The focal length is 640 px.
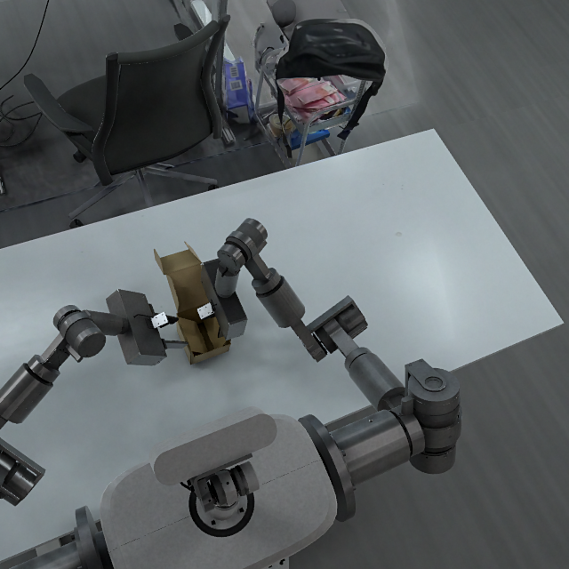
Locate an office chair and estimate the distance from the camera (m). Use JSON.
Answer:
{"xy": [173, 84], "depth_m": 1.960}

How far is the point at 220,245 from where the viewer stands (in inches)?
70.58

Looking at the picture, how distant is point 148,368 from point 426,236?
2.922 feet

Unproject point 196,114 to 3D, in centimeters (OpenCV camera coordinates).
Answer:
(-30.3, -58.8, 222.5)

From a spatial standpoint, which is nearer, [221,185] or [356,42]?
[356,42]

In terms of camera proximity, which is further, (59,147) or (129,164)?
(59,147)

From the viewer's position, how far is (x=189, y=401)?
1.573m

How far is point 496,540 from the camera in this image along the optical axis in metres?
2.286

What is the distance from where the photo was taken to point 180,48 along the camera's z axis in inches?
69.00

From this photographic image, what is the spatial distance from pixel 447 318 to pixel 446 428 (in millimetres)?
759

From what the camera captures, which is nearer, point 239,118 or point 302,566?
point 302,566

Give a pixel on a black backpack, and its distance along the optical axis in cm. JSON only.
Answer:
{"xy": [330, 42], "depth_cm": 228.2}

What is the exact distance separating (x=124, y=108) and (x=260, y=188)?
1.627 feet

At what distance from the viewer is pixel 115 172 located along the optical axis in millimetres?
2175

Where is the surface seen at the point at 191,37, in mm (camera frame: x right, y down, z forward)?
(-255, -678, 1770)

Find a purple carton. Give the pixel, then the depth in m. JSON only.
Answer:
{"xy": [236, 111], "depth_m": 2.948}

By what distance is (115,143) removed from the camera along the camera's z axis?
210.6cm

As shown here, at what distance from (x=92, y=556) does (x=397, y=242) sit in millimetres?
1277

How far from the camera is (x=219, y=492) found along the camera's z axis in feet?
2.559

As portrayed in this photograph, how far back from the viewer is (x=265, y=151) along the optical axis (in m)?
2.968
